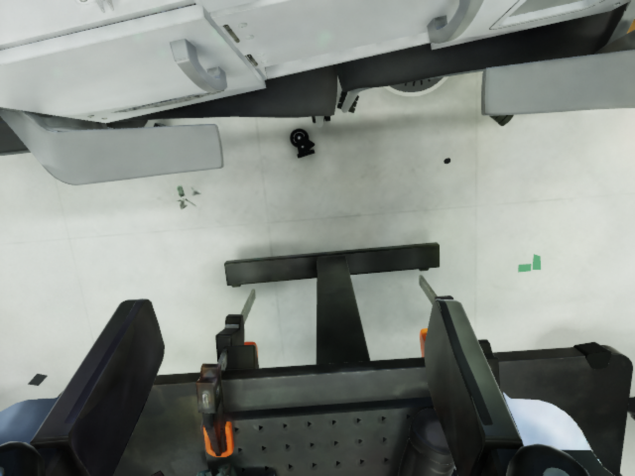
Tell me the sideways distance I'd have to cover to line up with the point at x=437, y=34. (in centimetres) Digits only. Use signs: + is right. 13.0
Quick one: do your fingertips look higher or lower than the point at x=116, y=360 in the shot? Higher.
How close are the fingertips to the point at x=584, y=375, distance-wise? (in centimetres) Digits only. 41.1
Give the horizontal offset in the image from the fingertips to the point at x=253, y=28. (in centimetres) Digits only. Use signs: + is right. -4.7
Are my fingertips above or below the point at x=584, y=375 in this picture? Above.
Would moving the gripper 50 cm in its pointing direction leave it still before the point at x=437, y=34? No.
